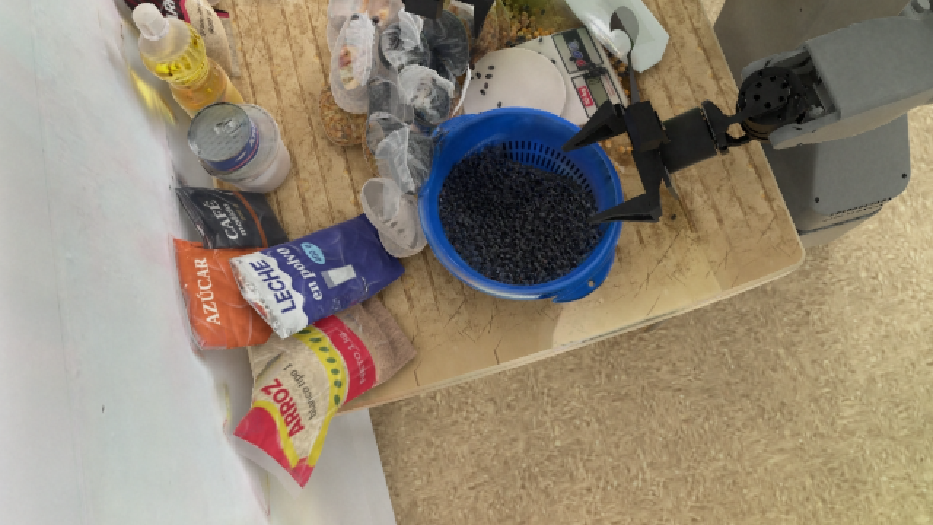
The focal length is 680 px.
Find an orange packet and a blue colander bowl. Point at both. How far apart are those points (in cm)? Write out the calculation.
Orange packet: pixel (219, 317), depth ≈ 82.7 cm
Blue colander bowl: pixel (535, 148), depth ≈ 95.9 cm
Difference across the image ≈ 45.6 cm
Depth difference = 95.9 - 82.7 = 13.2 cm
Straight-line distance = √(difference across the image² + depth difference²) = √(45.6² + 13.2²) = 47.5 cm
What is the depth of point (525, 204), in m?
0.943
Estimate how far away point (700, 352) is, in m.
1.660
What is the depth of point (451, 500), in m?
1.615
